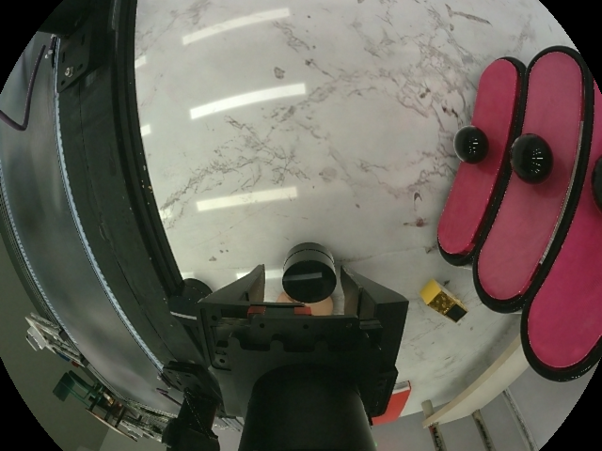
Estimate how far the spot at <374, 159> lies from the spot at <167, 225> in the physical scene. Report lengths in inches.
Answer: ~8.0 inches
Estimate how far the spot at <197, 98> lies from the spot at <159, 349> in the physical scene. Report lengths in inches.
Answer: ~14.4 inches
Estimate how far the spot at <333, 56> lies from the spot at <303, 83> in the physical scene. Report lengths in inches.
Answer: ~1.3 inches
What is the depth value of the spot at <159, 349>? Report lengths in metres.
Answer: ~0.281 metres
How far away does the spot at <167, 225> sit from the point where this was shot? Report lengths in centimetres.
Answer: ~20.1 centimetres
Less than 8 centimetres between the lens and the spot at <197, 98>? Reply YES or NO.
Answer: NO
